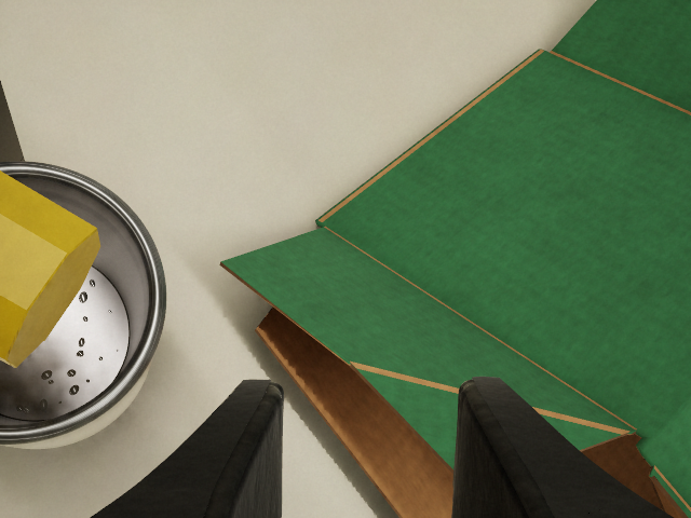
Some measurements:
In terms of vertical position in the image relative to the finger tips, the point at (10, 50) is further up.
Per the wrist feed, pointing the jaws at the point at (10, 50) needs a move up.
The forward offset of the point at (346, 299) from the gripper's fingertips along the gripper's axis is 5.1 inches.
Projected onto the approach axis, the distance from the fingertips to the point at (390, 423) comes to 5.4 inches.
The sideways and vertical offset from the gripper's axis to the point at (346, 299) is 0.1 inches left and 1.3 inches down.
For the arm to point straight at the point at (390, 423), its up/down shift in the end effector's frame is 3.3 inches down.
